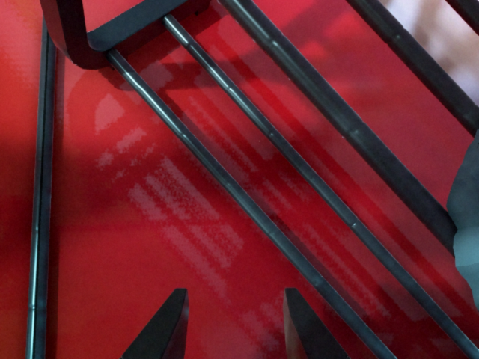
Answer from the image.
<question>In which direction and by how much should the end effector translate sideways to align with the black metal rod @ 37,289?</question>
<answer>Left 5.1 in</answer>
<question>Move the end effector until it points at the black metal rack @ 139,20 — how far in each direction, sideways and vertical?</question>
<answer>Left 3.1 in / up 2.7 in</answer>
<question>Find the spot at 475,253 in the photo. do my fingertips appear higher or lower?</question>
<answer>Lower</answer>
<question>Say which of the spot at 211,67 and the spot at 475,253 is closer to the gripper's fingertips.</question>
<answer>The spot at 475,253</answer>
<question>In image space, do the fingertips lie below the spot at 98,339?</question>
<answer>No</answer>
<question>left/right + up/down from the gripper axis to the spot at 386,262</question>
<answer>Right 4.7 in / down 4.2 in</answer>
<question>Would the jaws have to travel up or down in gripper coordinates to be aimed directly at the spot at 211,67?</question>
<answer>Up</answer>
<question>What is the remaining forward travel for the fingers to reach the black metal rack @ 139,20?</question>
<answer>9.1 in</answer>
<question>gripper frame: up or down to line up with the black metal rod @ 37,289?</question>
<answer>Down</answer>
